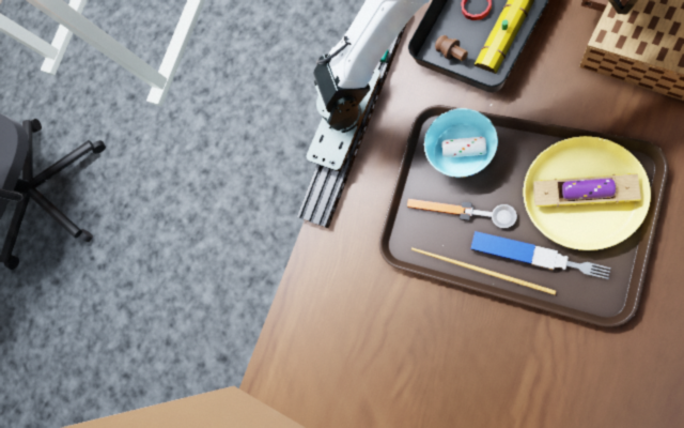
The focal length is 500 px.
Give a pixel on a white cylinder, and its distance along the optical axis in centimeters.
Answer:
(473, 147), 83.8 centimeters

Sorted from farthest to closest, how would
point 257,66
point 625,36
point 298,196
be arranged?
point 257,66
point 298,196
point 625,36

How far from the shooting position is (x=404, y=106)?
0.93m

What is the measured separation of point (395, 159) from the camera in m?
0.91

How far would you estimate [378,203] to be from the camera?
35.53 inches

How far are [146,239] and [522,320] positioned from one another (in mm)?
1518

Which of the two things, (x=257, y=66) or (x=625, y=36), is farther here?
(x=257, y=66)

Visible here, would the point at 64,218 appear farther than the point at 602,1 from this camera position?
Yes

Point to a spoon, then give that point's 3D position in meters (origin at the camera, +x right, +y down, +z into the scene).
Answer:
[502, 212], at (0.268, -0.003, 0.834)

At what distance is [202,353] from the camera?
5.771 feet

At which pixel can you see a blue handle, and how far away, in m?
[513,248], 0.807 m

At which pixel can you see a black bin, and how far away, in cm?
(446, 13), 93.4 cm

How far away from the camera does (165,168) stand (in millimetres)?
1950

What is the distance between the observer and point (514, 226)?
828 millimetres

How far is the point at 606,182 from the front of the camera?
2.516 ft

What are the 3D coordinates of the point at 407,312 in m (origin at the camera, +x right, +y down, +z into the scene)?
(0.112, 0.168, 0.852)

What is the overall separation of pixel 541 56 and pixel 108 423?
0.86 metres

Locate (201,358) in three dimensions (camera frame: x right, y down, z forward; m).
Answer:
(-0.493, 0.508, 1.756)

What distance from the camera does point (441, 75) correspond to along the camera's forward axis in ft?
3.01

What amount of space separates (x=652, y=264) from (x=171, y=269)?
1560mm

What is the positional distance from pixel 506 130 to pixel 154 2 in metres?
1.82
